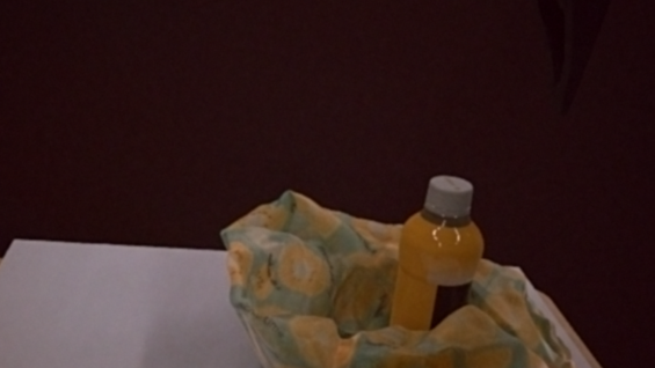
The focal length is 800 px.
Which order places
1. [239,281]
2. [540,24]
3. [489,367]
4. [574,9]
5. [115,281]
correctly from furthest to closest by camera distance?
[115,281], [239,281], [489,367], [540,24], [574,9]

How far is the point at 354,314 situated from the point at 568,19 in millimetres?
315

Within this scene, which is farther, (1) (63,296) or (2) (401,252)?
(1) (63,296)

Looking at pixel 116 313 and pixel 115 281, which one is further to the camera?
pixel 115 281

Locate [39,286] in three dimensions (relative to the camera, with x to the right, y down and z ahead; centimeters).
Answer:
(-24.8, 8.9, 67.9)

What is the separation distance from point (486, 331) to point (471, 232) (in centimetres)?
7.1

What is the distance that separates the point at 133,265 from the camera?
734 mm

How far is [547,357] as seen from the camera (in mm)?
608

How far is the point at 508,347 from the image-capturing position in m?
0.53

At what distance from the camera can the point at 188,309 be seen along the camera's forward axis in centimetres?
67.2

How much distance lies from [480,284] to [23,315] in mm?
367

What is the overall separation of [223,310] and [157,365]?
0.320 ft

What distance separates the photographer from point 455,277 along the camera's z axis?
22.07 inches

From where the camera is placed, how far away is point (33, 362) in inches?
22.67

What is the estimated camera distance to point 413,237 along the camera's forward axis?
564 mm

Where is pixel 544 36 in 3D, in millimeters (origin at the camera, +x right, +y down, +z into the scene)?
(122, -83, 458)

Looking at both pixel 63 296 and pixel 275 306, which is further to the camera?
pixel 63 296

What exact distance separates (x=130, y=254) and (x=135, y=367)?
188 mm

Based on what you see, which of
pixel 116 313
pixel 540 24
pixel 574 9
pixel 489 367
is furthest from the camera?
pixel 116 313

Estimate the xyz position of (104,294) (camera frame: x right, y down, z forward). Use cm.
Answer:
(-19.1, 9.5, 67.9)

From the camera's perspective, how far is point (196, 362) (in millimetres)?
601

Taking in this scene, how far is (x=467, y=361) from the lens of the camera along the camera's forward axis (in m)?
0.52

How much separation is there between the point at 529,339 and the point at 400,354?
138 millimetres
